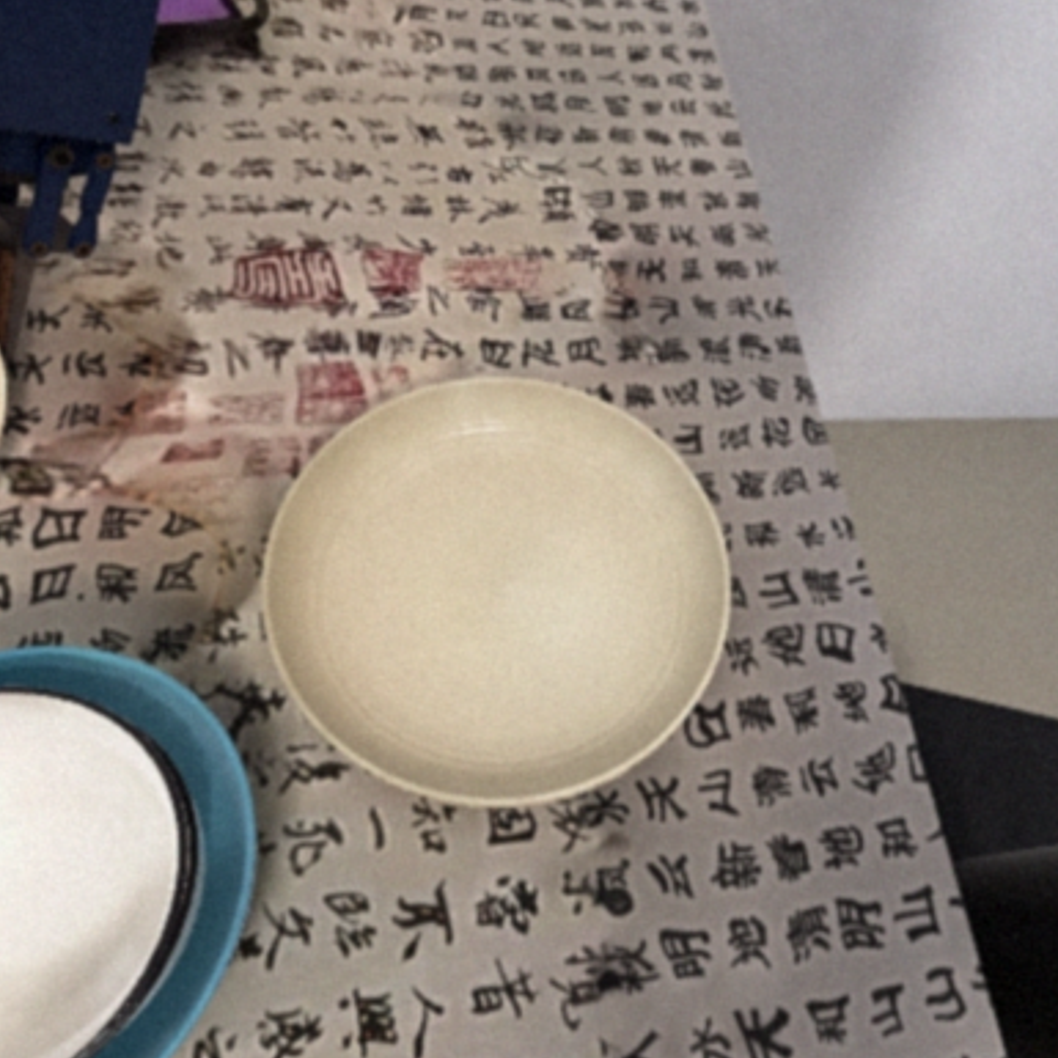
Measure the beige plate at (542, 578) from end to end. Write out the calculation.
Real size: about 19.5 cm
Edge pixels: (261, 590), (730, 590)
Size in the image = 730 - 261 = 469 px
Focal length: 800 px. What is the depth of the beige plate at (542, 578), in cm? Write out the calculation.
Distance from the camera = focal length * real size / size in the image = 800 * 19.5 / 469 = 33.3 cm
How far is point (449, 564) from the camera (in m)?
0.358
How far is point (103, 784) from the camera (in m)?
0.279
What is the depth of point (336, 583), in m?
0.344
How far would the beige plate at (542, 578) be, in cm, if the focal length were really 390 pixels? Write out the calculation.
Distance from the camera = focal length * real size / size in the image = 390 * 19.5 / 469 = 16.2 cm
